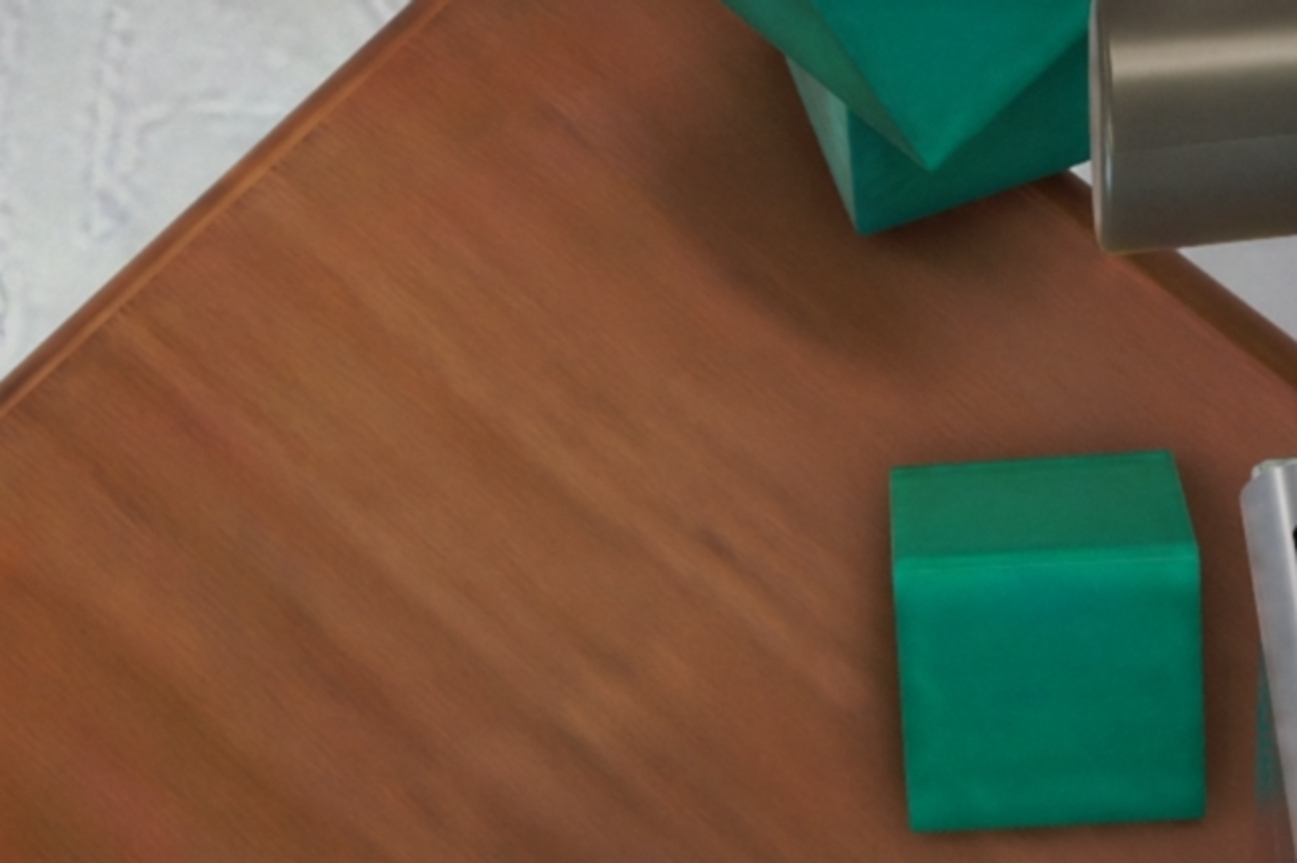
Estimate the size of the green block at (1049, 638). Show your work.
True size ≈ 3.9 cm
Opposite edges: (1039, 457), (1061, 824)
Apparent size = √((1061 - 1039)² + (824 - 457)²) = 368 px
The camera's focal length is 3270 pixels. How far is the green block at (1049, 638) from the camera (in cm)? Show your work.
Distance from the camera = focal length · true size / apparent size = 3270 · 3.9 / 368 = 34.7 cm
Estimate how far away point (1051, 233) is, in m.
0.350
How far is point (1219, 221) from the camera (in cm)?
9.7
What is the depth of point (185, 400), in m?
0.355
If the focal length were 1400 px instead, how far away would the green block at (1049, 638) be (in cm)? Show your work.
Distance from the camera = focal length · true size / apparent size = 1400 · 3.9 / 368 = 14.8 cm
